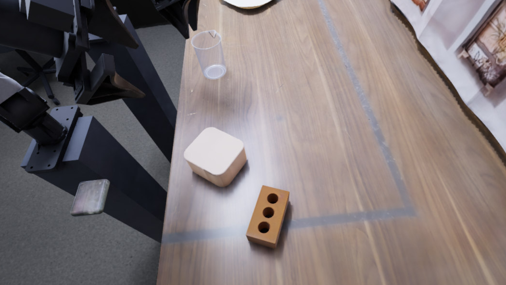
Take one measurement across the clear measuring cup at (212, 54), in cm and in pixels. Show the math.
Physical size ≈ 6.8 cm
Edge pixels: (197, 57), (223, 53)
Size in the image = sqrt((223 - 197)^2 + (57 - 53)^2) = 26 px
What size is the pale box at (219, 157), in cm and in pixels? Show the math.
Physical size ≈ 11.5 cm
Edge pixels: (192, 141), (240, 169)
Size in the image = sqrt((240 - 192)^2 + (169 - 141)^2) = 56 px
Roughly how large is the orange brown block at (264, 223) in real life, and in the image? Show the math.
Physical size ≈ 10.6 cm
Edge pixels: (259, 244), (275, 188)
Size in the image = sqrt((275 - 259)^2 + (244 - 188)^2) = 58 px
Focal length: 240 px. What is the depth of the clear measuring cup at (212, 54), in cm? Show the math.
Distance = focal length * physical size / size in the image = 240 * 6.8 / 26 = 62.8 cm
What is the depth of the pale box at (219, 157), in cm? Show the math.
Distance = focal length * physical size / size in the image = 240 * 11.5 / 56 = 49.3 cm
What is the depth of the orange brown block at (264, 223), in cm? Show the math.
Distance = focal length * physical size / size in the image = 240 * 10.6 / 58 = 43.9 cm
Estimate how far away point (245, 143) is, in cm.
55.7
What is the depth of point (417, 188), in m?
0.476
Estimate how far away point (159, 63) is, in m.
2.123
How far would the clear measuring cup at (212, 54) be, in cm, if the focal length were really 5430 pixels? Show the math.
Distance = focal length * physical size / size in the image = 5430 * 6.8 / 26 = 1420.2 cm
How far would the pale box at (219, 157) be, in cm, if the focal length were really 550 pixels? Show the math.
Distance = focal length * physical size / size in the image = 550 * 11.5 / 56 = 112.9 cm
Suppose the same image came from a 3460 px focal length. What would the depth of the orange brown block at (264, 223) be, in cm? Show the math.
Distance = focal length * physical size / size in the image = 3460 * 10.6 / 58 = 632.3 cm
